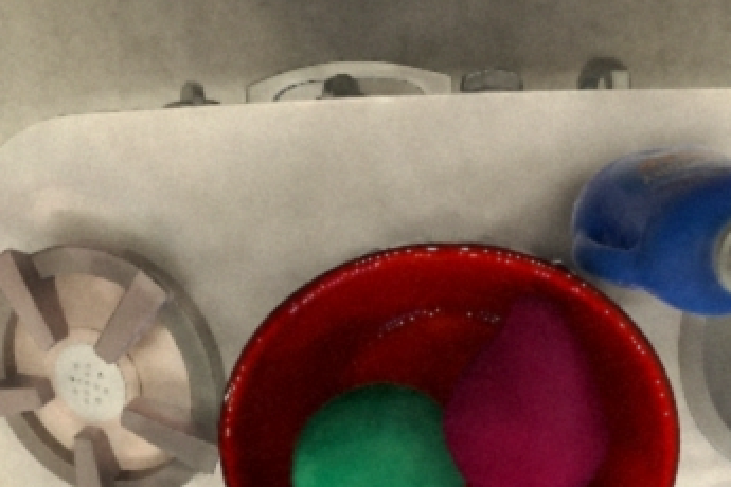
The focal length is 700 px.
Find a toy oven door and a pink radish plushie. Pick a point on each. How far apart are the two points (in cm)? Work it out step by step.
Toy oven door: at (304, 75), depth ≈ 39.7 cm
Pink radish plushie: at (524, 460), depth ≈ 20.7 cm
Gap in the image plane ≈ 18.4 cm
Depth gap = 39.7 − 20.7 = 19.0 cm
Total distance = √(gap in the image plane² + depth gap²) = √(18.4² + 19.0²) = 26.4 cm
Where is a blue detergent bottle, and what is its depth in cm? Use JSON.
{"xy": [681, 221], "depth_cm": 19.0}
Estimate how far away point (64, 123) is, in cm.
28.5
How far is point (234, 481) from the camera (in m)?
0.22
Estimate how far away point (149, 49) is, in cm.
71.2
